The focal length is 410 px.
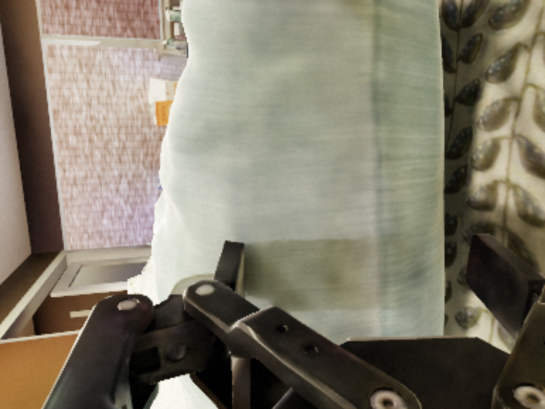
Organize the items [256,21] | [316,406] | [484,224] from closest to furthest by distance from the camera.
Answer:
[316,406] < [256,21] < [484,224]

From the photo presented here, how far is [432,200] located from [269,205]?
0.244 ft

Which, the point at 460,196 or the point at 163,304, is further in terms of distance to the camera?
the point at 460,196

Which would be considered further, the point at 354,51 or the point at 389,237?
the point at 389,237

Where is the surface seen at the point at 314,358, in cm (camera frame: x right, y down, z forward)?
(0.8, 2.9, 7.9)

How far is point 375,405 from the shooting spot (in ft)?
0.221

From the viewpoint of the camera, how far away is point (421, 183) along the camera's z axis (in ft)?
0.520

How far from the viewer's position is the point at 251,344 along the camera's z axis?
0.087 metres

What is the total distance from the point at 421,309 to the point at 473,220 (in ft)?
0.183

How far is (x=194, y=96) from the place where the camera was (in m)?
0.130

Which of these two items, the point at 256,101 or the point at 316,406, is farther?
the point at 256,101

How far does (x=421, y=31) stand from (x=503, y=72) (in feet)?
0.204

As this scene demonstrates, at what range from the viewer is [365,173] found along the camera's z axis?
0.460 feet

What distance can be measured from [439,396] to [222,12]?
10.9cm

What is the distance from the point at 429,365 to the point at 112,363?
0.065 meters

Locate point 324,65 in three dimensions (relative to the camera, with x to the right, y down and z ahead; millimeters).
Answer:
(16, -42, 121)

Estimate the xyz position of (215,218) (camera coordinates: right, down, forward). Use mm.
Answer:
(-19, 5, 143)

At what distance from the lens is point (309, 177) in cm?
13.6

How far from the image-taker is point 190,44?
129 mm

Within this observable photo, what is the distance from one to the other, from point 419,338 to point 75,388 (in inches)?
2.83

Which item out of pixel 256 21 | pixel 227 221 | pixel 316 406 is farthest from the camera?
pixel 227 221

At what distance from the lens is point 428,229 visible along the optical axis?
16.8cm

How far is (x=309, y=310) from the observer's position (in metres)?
0.154
